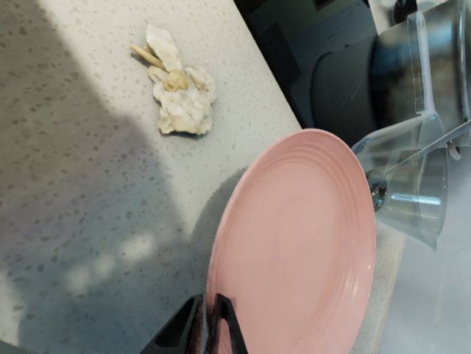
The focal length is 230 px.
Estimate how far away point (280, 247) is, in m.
0.178
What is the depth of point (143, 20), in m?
0.161
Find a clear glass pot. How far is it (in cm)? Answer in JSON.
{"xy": [397, 183], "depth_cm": 25.8}
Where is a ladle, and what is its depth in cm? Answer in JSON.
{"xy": [446, 139], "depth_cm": 32.2}
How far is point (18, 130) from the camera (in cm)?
12.0
